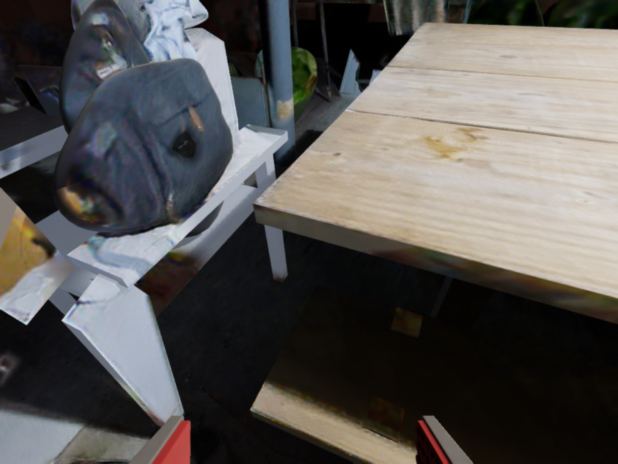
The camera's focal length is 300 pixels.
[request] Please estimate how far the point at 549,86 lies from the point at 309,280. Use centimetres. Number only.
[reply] 86.9
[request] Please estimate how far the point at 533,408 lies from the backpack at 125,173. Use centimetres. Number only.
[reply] 67.3
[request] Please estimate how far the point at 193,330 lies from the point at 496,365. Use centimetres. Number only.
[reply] 87.3
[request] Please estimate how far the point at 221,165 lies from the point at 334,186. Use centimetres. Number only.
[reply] 35.1
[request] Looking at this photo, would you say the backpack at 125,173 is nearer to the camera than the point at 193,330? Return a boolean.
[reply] true
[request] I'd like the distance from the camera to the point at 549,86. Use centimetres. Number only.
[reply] 54.5
